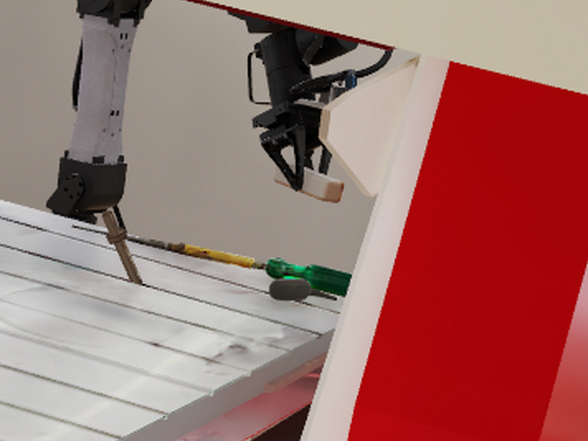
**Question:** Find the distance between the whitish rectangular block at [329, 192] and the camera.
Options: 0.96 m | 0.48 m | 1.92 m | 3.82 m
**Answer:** 3.82 m

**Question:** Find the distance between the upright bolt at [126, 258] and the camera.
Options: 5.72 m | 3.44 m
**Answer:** 3.44 m

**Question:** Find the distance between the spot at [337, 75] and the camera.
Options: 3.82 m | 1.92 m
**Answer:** 3.82 m

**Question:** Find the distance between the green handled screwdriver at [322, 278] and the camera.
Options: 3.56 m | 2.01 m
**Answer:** 3.56 m

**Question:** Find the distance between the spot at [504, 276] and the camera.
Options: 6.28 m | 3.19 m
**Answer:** 3.19 m

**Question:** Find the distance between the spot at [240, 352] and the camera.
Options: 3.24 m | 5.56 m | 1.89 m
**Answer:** 3.24 m

